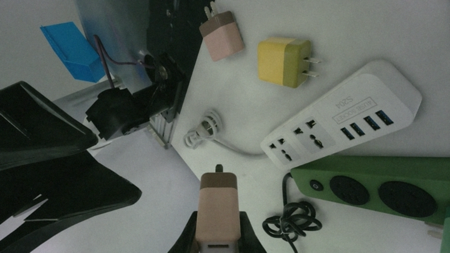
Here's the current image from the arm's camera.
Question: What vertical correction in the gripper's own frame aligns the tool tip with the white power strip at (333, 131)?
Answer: 6.2 cm up

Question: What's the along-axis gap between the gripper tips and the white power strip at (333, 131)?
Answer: 4.6 cm

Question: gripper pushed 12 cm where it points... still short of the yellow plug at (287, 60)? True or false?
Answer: False

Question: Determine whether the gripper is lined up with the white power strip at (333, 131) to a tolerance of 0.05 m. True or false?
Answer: False

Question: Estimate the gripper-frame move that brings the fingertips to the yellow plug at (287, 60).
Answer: 6.1 cm to the right, then 12.5 cm up, then 6.0 cm forward

